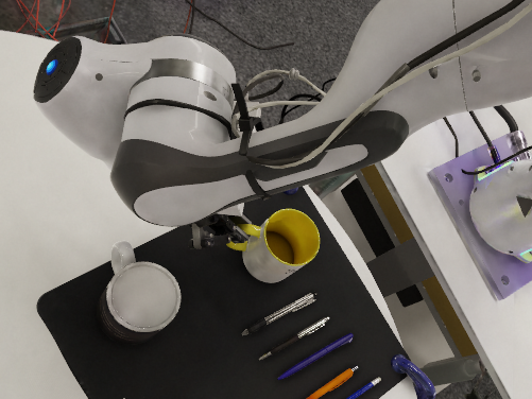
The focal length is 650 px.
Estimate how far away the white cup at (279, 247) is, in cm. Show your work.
True span ≈ 8.1 cm
Edges: (263, 223), (295, 271)
Span in pixels = sqrt((295 - 263)^2 + (271 - 223)^2) = 58 px
Depth = focal length * true span / span in pixels = 650 * 8.1 / 58 = 90.8 cm
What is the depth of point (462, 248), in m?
1.11
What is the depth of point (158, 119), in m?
0.55
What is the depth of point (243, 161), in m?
0.53
